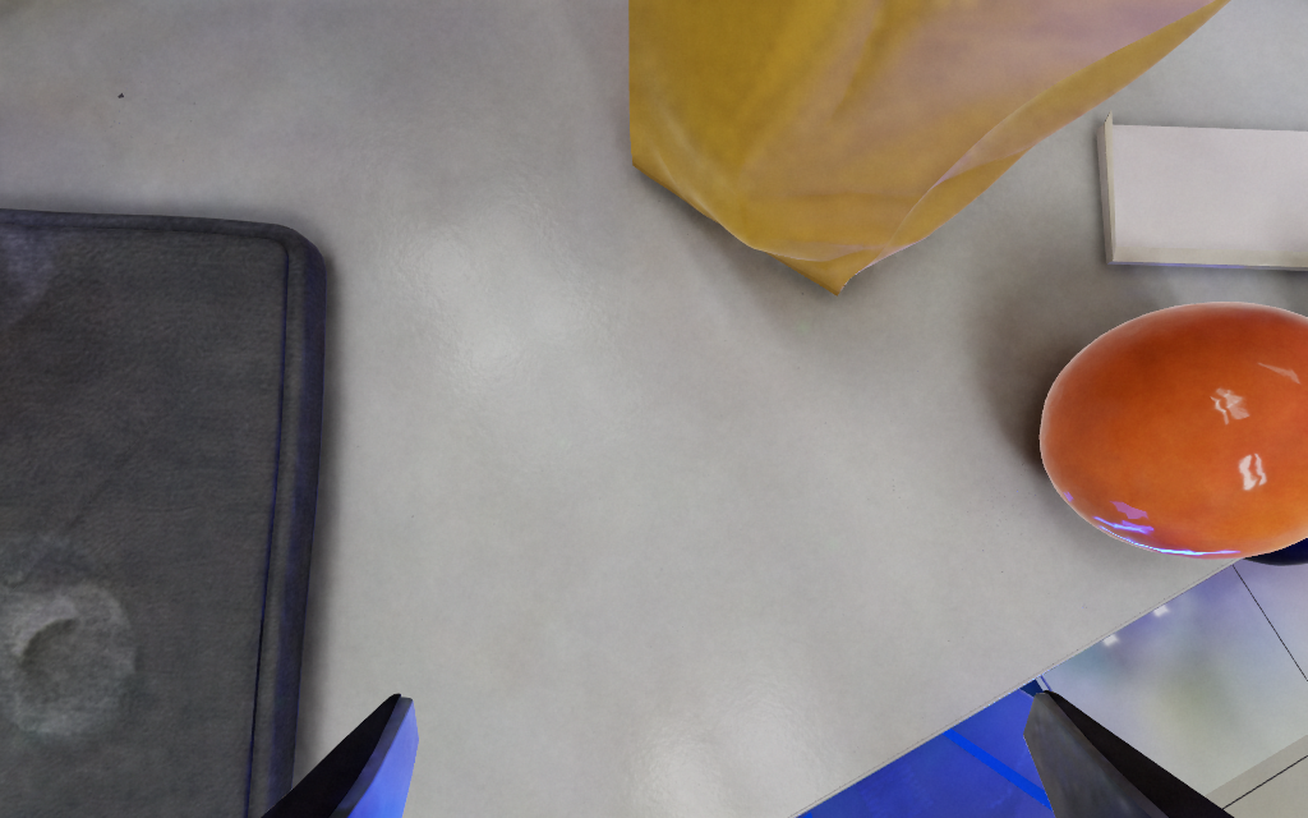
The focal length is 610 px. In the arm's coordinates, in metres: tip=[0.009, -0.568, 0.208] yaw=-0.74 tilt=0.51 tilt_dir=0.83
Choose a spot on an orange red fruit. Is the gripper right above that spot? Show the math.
Orange red fruit: pixel (1193, 407)
Spot straight below the gripper: (682, 565)
Error right in the picture: about 0.128 m
Error up in the picture: about 0.051 m
Picture right, in the arm's axes = (cos(yaw), sin(yaw)) = (cos(-0.74), sin(-0.74)) = (0.738, -0.674)
Picture up, in the arm's axes = (-sin(yaw), cos(yaw)) = (0.674, 0.738)
Move = error right * picture right + error up * picture up = 0.128 * (0.738, -0.674) + 0.051 * (0.674, 0.738) = (0.129, -0.049) m
New position = tip + move = (0.009, -0.568) + (0.129, -0.049) = (0.138, -0.617) m
Distance to move = sqrt(0.129^2 + (-0.049)^2) = 0.138 m
Lined up (within 0.02 m)? 0.138 >= 0.02, so no
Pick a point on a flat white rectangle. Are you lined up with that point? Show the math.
Flat white rectangle: pixel (1238, 187)
Spot straight below the gripper: (682, 565)
Error right in the picture: about 0.208 m
Error up in the picture: about 0.138 m
Picture right, in the arm's axes = (cos(yaw), sin(yaw)) = (cos(-0.74), sin(-0.74)) = (0.738, -0.674)
Picture up, in the arm's axes = (-sin(yaw), cos(yaw)) = (0.674, 0.738)
Move = error right * picture right + error up * picture up = 0.208 * (0.738, -0.674) + 0.138 * (0.674, 0.738) = (0.247, -0.038) m
New position = tip + move = (0.009, -0.568) + (0.247, -0.038) = (0.256, -0.606) m
Distance to move = sqrt(0.247^2 + (-0.038)^2) = 0.250 m
Lined up (within 0.02 m)? 0.250 >= 0.02, so no
